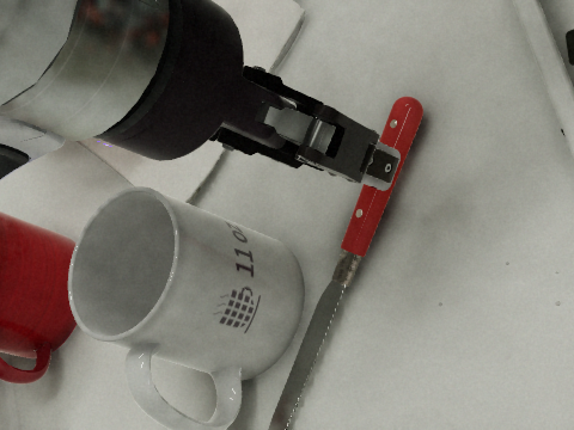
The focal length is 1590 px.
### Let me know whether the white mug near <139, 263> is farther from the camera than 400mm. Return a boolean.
True

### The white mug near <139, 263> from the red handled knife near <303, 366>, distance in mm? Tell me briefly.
They're about 108mm apart.

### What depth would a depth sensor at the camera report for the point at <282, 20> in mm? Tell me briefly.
Somewhere near 908mm.

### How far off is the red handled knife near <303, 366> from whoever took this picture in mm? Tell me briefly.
The depth is 828mm.

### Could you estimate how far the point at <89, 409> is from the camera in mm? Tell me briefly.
The depth is 937mm.

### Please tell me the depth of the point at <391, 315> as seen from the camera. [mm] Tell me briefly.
Estimated at 801mm.

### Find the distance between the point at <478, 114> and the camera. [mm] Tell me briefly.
799mm or so.

